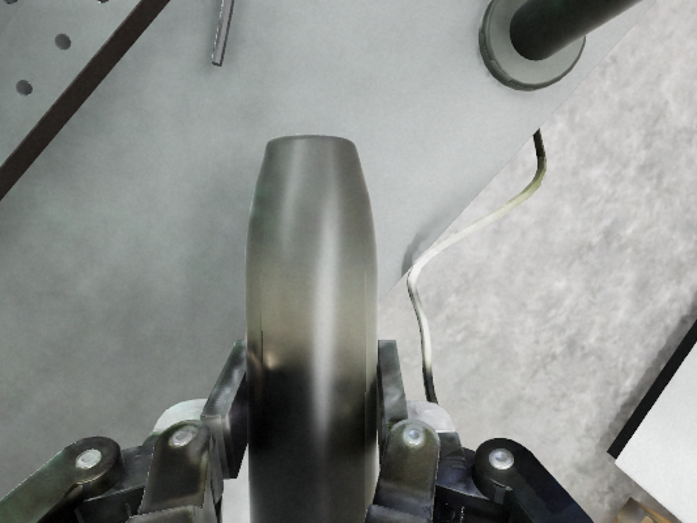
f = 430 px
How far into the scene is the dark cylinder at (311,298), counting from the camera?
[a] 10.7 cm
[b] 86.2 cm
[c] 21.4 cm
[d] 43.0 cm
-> a
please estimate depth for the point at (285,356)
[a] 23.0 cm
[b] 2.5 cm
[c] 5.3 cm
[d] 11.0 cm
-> d
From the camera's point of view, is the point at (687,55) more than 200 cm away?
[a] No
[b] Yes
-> a
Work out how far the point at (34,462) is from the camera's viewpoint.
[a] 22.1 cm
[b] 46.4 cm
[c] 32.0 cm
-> a
